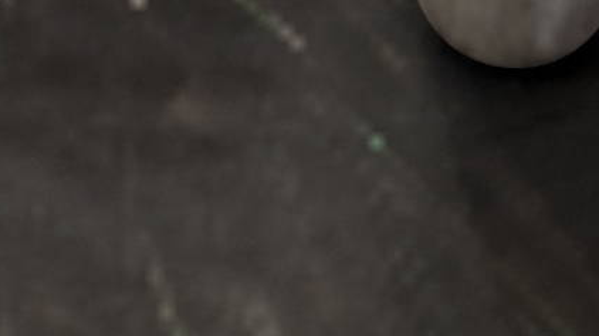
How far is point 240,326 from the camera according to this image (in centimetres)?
42.8

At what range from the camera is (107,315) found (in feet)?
1.424

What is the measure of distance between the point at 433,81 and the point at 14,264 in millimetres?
159

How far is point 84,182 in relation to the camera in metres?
0.462

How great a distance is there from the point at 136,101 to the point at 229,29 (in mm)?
45

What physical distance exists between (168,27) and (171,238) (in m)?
0.090

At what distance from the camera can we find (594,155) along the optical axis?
1.488 ft

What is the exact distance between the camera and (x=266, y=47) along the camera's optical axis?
0.488m

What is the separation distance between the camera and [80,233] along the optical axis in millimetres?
452

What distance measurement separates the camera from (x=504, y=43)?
1.467 feet

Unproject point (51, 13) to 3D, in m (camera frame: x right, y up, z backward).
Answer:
(-0.093, 0.058, -0.504)

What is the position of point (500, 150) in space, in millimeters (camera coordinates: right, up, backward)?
(69, 6, -457)

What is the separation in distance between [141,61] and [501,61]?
0.130 m

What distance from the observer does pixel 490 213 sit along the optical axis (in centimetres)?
44.4

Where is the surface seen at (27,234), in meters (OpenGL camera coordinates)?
(-0.092, -0.023, -0.453)

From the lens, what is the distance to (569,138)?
1.502ft
